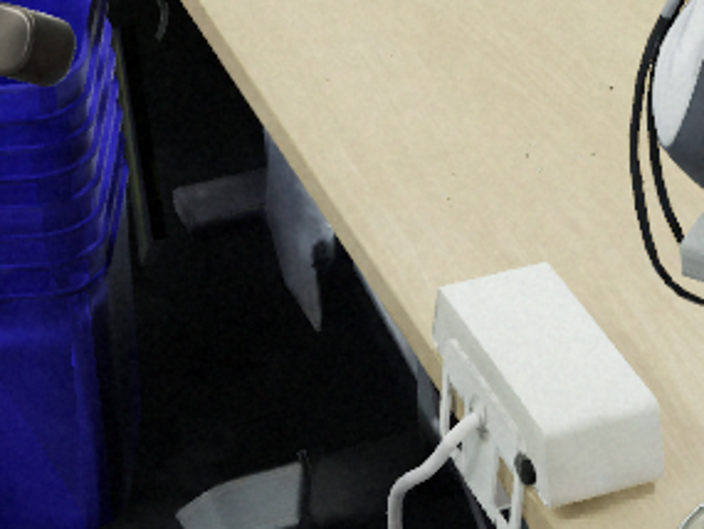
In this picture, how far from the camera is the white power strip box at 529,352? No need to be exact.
I'd say 5 feet.
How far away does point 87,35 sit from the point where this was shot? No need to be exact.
Roughly 8 feet.
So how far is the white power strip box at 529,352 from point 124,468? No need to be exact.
Around 4 feet.
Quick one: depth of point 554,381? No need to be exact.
It's roughly 5 feet from the lens.
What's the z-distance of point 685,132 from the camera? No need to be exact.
Maybe 4 feet.
